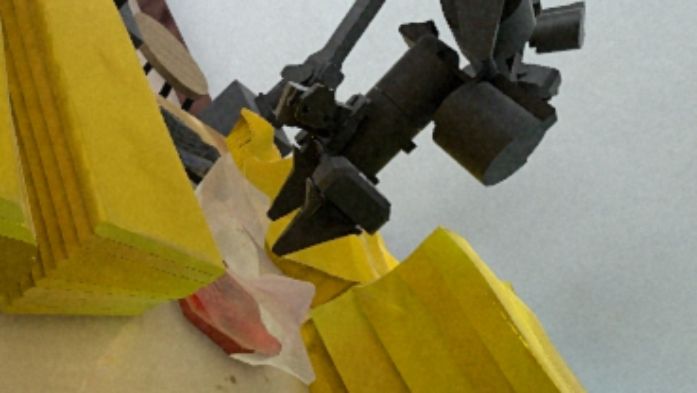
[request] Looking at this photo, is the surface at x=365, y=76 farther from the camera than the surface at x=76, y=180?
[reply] Yes
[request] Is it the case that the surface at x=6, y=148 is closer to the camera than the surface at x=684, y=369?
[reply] Yes
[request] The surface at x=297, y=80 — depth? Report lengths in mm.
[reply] 1066 millimetres
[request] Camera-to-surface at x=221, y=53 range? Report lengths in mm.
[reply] 1953 millimetres
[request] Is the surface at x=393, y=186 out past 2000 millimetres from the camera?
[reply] No
